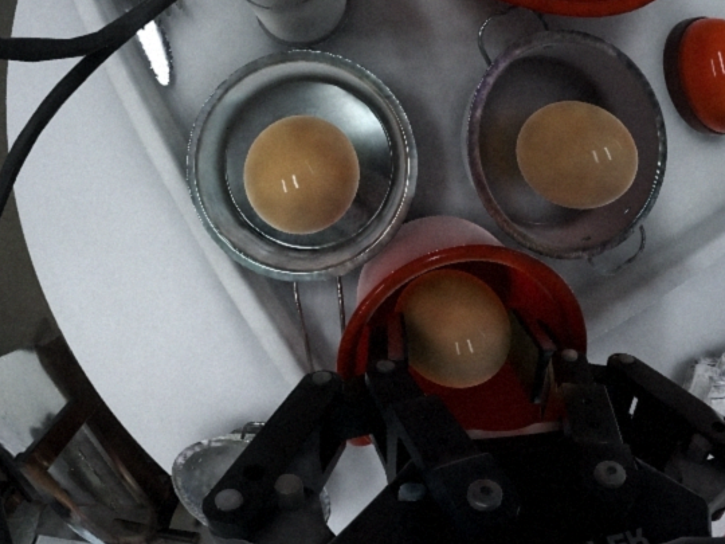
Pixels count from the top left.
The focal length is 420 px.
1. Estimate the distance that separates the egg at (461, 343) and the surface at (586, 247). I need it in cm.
8.0
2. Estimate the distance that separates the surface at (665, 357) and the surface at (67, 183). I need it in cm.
40.3
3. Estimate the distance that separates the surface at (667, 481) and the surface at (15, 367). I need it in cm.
96.4
